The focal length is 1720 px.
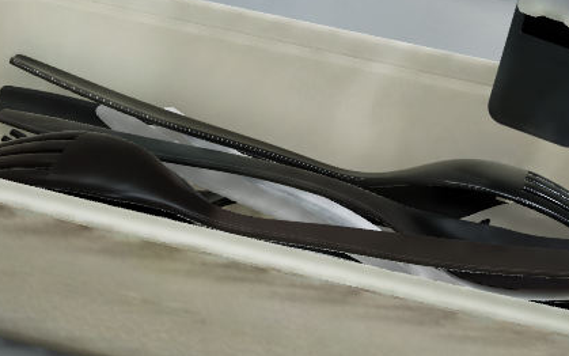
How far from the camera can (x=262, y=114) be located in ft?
1.551

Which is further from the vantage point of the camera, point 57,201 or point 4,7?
point 4,7

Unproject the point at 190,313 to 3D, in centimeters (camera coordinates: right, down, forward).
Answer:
(-2.0, 2.8, 36.0)

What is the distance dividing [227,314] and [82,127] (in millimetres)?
111

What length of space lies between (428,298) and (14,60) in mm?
169

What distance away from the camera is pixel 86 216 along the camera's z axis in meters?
0.340

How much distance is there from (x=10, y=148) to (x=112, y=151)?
2.8 centimetres

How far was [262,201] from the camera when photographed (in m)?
0.433

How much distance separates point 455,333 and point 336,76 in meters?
0.140

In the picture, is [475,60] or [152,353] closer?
[152,353]

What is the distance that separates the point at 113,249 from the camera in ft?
1.161

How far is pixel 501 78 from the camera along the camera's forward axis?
0.366 m

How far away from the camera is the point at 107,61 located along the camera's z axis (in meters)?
0.480

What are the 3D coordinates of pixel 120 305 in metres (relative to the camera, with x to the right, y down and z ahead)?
(-0.035, 0.027, 0.365)

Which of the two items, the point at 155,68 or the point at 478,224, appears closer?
the point at 478,224

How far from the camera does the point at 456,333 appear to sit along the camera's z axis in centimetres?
34.3

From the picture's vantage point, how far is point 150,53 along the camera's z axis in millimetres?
478
